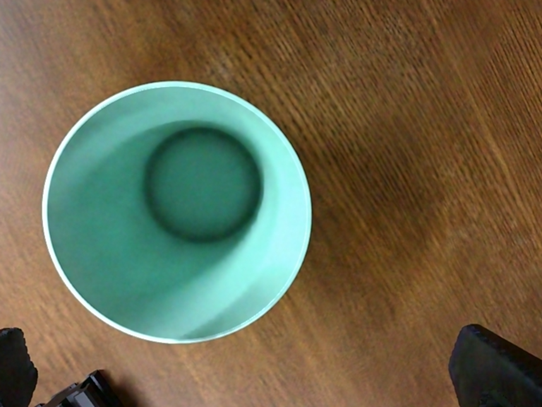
Compare the depth of the mint green cup @ column 142, row 227 and the surface at column 82, row 266; which is closer to the camera?
the surface at column 82, row 266

I'd like to know the distance between the surface at column 130, row 307 and the mint green cup @ column 142, row 227. Give it in cm. A rough figure will do.
6 cm

Please report the distance between the lens and the surface at column 238, row 311. Give it in cm. A rough figure will do.
14 cm

How long would a straight line from the surface at column 7, row 100 to the surface at column 180, row 23 be? Give it in cm. A rough figure will do.
8 cm

